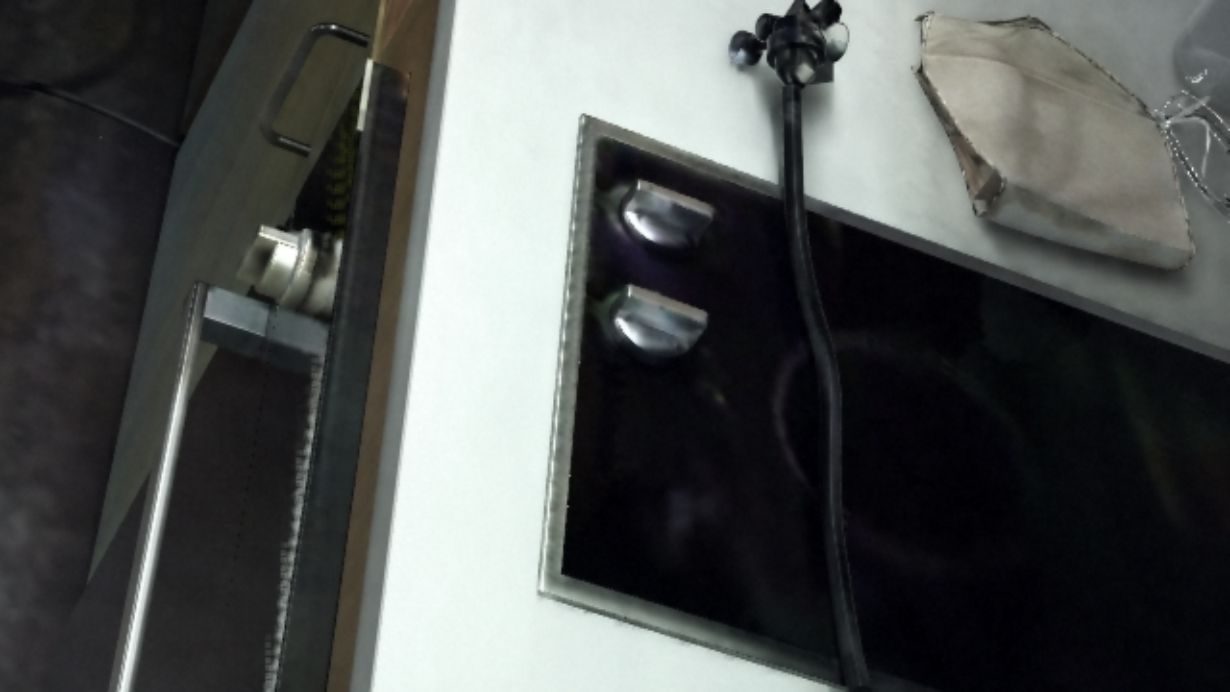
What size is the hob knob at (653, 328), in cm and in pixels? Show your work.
Real span ≈ 4.3 cm
Opposite edges: (609, 311), (693, 344)
Span in pixels = √((693 − 609)² + (344 − 311)²) = 90 px
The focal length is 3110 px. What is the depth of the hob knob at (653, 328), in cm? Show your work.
Distance from the camera = focal length × real span ÷ span in pixels = 3110 × 4.3 ÷ 90 = 148.6 cm
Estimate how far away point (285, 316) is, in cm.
171.7
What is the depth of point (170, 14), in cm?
277.1
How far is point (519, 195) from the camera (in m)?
1.51
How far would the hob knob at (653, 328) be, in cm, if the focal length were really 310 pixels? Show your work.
Distance from the camera = focal length × real span ÷ span in pixels = 310 × 4.3 ÷ 90 = 14.8 cm
